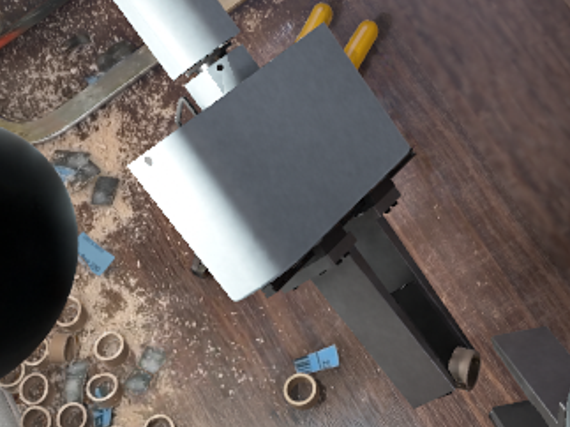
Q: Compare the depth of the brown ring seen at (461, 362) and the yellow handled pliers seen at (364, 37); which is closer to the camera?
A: the brown ring
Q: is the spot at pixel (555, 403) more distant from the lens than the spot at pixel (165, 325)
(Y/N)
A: N
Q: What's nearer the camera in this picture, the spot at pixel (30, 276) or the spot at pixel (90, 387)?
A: the spot at pixel (30, 276)
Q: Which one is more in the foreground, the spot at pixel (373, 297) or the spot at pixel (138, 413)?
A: the spot at pixel (373, 297)
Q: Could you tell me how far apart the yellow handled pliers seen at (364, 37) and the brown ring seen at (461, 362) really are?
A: 0.325 metres
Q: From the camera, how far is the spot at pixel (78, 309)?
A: 0.989 metres
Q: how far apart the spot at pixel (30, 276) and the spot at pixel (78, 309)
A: 0.355 metres
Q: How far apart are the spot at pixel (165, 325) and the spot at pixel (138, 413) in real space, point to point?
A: 0.060 metres
